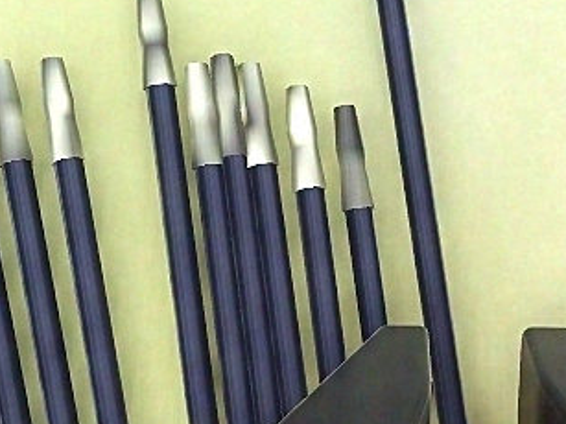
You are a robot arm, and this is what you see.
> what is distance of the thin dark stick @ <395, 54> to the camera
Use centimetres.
About 12.1cm.
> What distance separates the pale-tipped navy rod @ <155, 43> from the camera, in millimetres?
Around 122mm.
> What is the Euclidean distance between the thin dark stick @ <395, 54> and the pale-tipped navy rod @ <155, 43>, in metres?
They're about 0.024m apart.
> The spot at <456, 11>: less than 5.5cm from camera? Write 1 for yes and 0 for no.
0
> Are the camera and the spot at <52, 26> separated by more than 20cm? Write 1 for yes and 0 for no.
0
